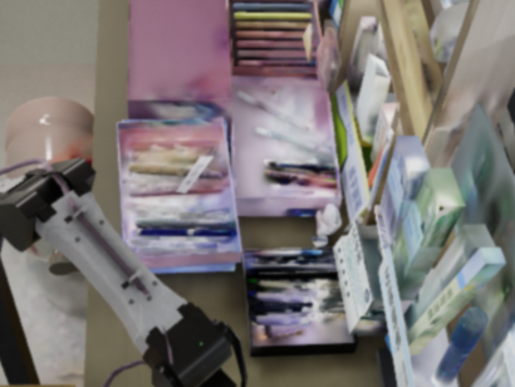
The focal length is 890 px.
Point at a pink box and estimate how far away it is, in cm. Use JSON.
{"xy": [182, 39], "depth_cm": 147.5}
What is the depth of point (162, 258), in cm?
124.3
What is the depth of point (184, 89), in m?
1.41
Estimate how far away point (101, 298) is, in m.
1.29
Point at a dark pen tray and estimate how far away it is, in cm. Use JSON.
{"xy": [312, 341], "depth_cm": 126.4}
